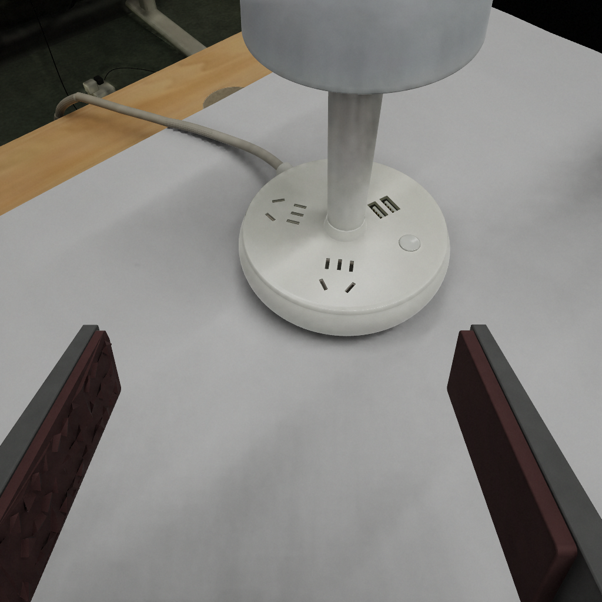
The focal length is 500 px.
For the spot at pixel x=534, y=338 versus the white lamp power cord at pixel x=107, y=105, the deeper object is the white lamp power cord at pixel x=107, y=105.
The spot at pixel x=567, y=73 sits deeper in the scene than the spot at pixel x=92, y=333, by 29.3 centimetres.
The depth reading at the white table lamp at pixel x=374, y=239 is 27.0 centimetres.
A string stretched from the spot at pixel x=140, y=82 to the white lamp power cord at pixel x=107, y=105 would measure 7.7 centimetres.
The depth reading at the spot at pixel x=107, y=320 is 27.8 centimetres.
